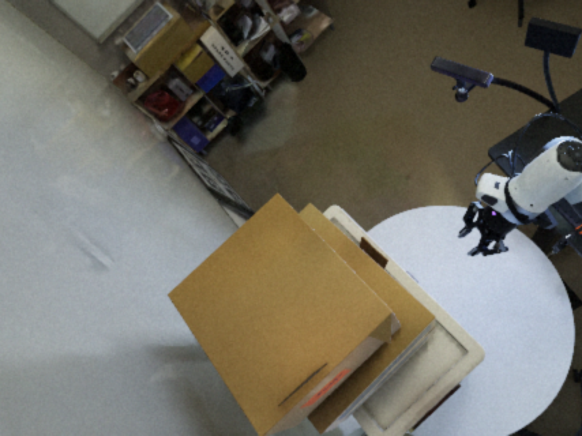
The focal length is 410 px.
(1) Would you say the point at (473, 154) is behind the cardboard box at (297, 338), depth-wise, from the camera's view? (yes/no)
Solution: yes
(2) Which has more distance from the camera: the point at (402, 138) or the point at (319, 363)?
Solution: the point at (402, 138)
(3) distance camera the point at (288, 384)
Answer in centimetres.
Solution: 53.9 cm
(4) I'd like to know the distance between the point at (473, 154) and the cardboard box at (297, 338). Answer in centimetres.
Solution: 228.5 cm
